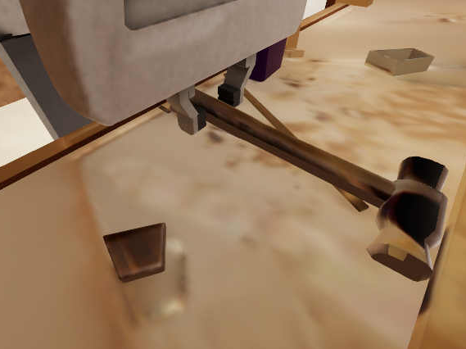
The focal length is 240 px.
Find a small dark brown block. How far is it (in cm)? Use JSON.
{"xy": [130, 251], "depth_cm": 18.1}
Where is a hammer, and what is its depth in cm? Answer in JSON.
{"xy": [402, 212], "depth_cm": 12.2}
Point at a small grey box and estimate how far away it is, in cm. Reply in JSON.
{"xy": [379, 59], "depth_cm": 37.3}
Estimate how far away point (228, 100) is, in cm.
21.3
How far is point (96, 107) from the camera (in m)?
0.109
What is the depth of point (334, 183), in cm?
14.8
